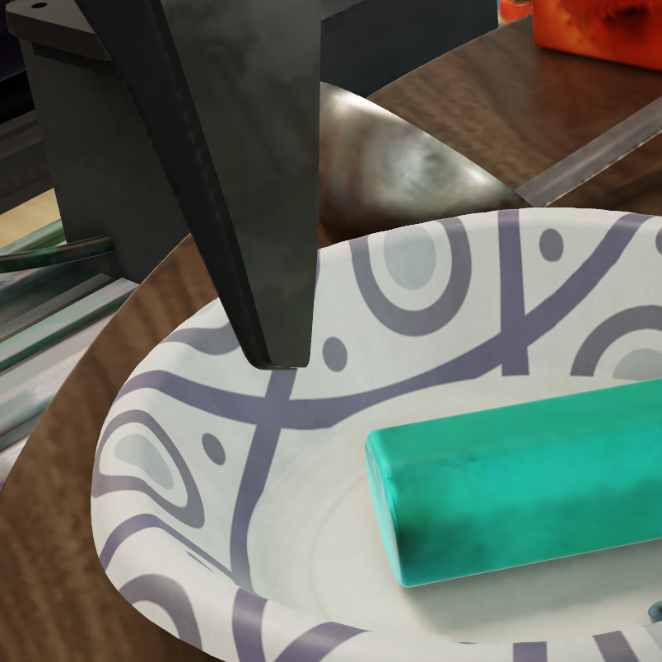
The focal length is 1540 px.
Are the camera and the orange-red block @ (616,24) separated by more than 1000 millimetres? No
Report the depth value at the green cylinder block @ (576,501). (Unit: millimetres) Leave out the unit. 271
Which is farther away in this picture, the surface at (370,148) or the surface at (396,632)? surface at (370,148)
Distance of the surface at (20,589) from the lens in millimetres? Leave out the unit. 301
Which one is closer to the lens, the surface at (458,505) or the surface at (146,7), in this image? surface at (146,7)
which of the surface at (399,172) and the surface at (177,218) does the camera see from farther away surface at (177,218)
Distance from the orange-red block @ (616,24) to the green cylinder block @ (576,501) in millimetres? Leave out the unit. 252
